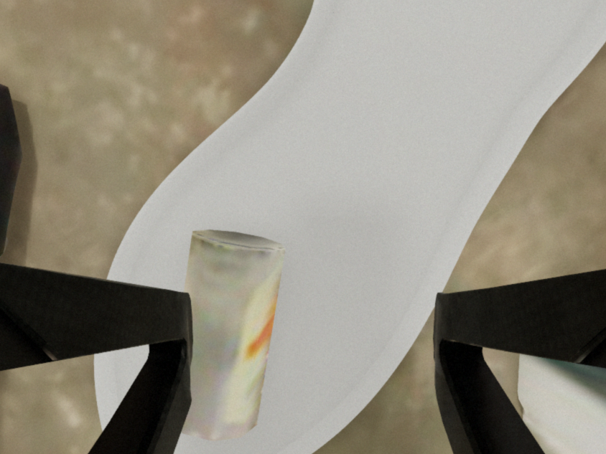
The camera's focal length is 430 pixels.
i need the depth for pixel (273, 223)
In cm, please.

Approx. 16.3 cm.

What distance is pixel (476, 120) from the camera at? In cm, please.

Approx. 15.1 cm.

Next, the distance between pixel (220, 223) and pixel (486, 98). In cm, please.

Approx. 10.7 cm.

